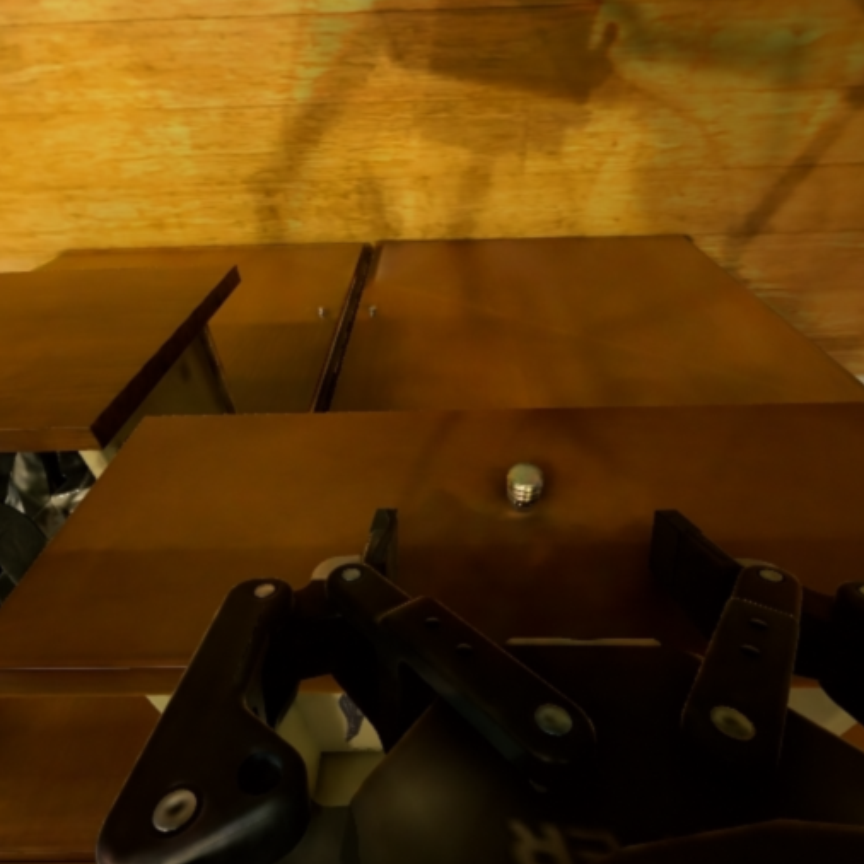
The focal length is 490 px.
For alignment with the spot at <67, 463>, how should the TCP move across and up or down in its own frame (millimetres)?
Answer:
left 309 mm and down 47 mm
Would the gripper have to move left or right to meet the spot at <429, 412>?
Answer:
left
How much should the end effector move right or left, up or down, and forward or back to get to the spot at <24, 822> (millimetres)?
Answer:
left 283 mm, down 239 mm and forward 73 mm
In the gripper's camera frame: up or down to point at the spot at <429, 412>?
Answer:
up
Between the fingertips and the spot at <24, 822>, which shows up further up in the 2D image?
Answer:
the fingertips
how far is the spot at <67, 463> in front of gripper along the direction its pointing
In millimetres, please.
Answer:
196 mm
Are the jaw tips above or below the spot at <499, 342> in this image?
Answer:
below
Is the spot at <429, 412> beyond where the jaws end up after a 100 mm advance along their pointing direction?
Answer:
no
